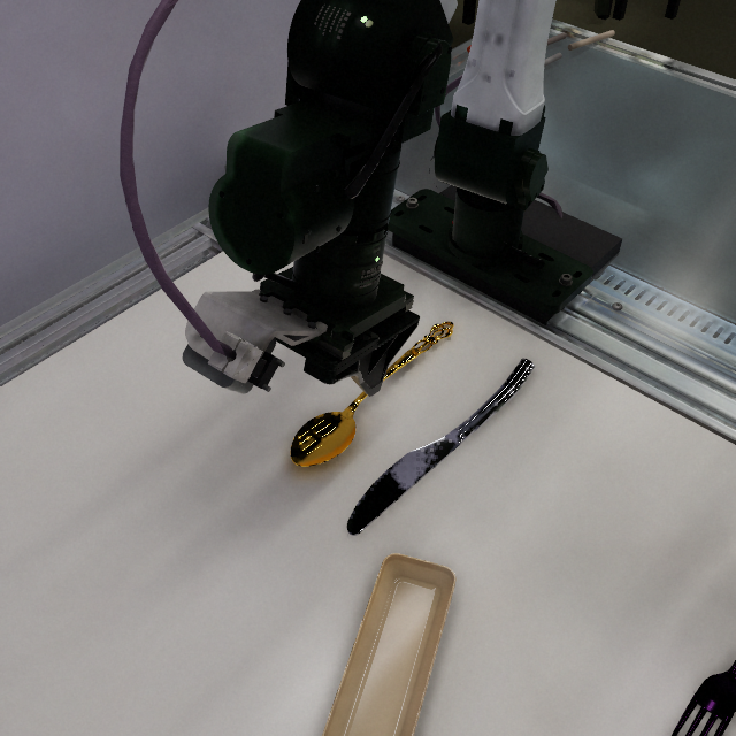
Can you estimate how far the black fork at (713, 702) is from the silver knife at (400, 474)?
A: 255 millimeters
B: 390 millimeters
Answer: A
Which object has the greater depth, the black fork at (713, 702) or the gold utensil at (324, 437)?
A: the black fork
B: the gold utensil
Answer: B
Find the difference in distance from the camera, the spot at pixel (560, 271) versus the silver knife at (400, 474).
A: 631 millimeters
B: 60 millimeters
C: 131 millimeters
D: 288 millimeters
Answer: C
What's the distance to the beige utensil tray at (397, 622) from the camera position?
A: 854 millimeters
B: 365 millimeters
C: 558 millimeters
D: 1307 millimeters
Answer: C
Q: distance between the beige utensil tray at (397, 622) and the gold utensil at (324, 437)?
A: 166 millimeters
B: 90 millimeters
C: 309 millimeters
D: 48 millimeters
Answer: A
